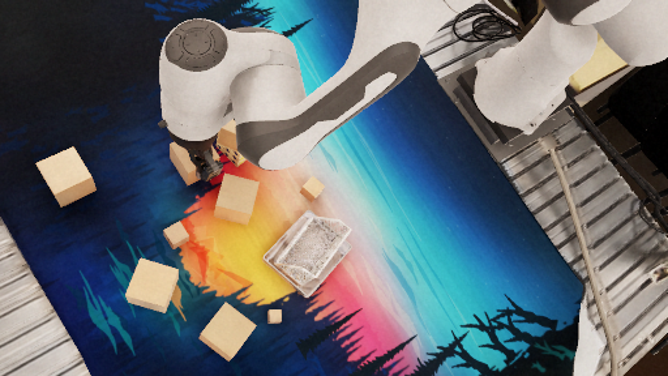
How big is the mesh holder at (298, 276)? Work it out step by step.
True span: about 12.0 cm
Opposite edges: (291, 276), (335, 219)
Apparent span = sqrt((335 - 291)^2 + (276 - 219)^2) = 72 px
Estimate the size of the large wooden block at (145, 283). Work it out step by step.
True span: about 6.3 cm
Opposite edges: (131, 278), (172, 292)
Apparent span = sqrt((172 - 131)^2 + (292 - 278)^2) = 43 px
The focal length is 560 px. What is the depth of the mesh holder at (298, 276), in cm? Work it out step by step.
Distance = focal length * true span / apparent span = 560 * 12.0 / 72 = 93.3 cm
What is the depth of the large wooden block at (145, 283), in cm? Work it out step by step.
Distance = focal length * true span / apparent span = 560 * 6.3 / 43 = 82.0 cm
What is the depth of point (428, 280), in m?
1.02
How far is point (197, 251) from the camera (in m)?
0.93
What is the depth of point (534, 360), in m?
1.01
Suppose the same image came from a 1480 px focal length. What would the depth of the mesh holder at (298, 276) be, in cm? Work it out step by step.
Distance = focal length * true span / apparent span = 1480 * 12.0 / 72 = 246.7 cm
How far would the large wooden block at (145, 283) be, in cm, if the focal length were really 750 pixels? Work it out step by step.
Distance = focal length * true span / apparent span = 750 * 6.3 / 43 = 109.9 cm
